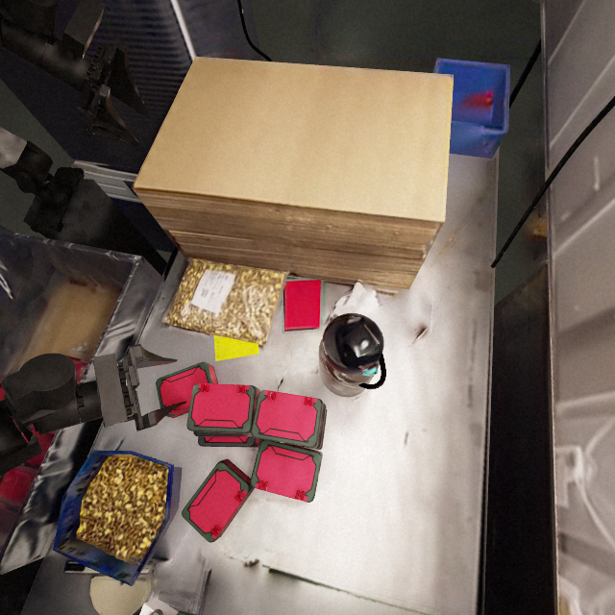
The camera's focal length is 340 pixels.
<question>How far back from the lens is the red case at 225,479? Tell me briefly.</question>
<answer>Somewhere near 0.564 m.</answer>
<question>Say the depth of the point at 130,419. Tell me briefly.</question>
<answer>Estimated at 0.549 m.</answer>
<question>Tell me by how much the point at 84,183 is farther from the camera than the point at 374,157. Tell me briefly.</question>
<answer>Roughly 0.333 m farther from the camera.</answer>
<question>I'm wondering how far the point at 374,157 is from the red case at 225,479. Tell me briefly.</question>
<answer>roughly 0.589 m</answer>
